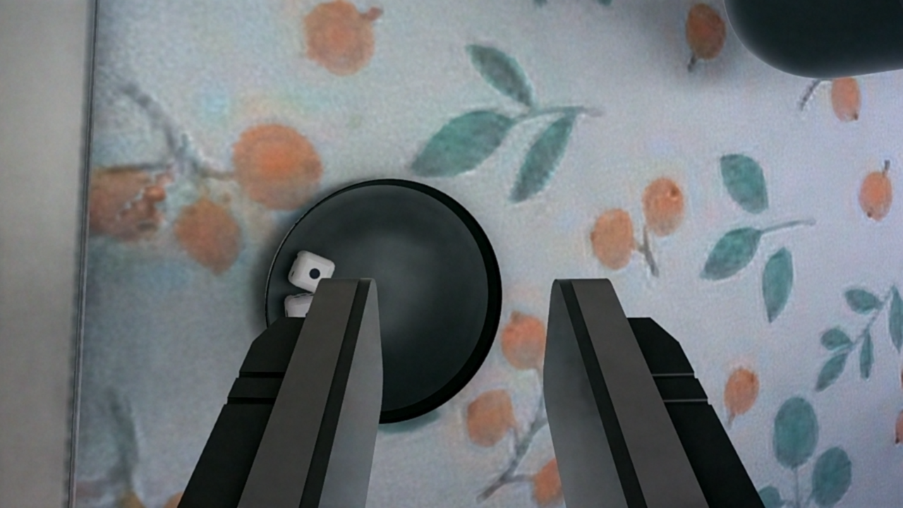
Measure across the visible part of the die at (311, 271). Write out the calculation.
Real span ~ 1.2 cm
Endpoints: (304, 289), (318, 255)
Span in the image = sqrt((318 - 304)**2 + (289 - 255)**2) = 37 px
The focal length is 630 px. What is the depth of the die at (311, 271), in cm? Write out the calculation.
Distance = focal length * real span / span in the image = 630 * 1.2 / 37 = 20.4 cm
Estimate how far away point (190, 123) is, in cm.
19.9
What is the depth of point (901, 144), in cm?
33.2
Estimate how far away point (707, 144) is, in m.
0.282
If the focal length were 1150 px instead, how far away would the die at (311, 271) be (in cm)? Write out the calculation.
Distance = focal length * real span / span in the image = 1150 * 1.2 / 37 = 37.3 cm
